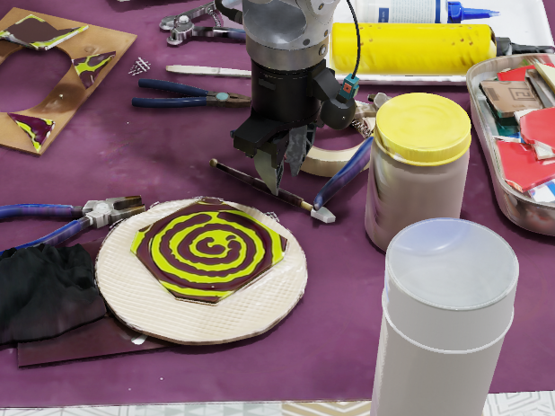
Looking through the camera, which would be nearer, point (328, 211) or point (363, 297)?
point (363, 297)

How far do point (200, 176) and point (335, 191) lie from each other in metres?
0.151

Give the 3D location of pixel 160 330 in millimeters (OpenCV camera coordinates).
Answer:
(-105, 110, 1108)

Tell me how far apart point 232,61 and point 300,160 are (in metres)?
0.249

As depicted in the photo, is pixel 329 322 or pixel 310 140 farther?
pixel 310 140

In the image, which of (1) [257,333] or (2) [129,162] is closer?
(1) [257,333]

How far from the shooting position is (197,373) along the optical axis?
1092mm

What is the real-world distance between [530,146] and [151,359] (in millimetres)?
441

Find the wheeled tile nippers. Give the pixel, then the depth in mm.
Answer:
(183,24), 1468 mm

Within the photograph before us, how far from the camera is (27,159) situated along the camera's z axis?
130.8cm

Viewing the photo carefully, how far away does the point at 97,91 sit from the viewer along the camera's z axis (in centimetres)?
139.9

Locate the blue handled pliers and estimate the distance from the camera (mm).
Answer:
[101, 212], 1221 mm

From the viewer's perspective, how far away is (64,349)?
1.104 meters

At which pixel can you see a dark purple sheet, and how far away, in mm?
(63, 349), 1103 mm

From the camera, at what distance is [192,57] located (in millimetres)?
1452

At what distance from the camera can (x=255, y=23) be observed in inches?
43.55

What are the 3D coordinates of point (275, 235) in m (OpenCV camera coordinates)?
(-0.002, 0.027, 1.208)

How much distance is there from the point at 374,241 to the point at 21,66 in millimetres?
494

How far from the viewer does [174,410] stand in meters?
1.062

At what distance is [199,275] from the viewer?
1.160 m
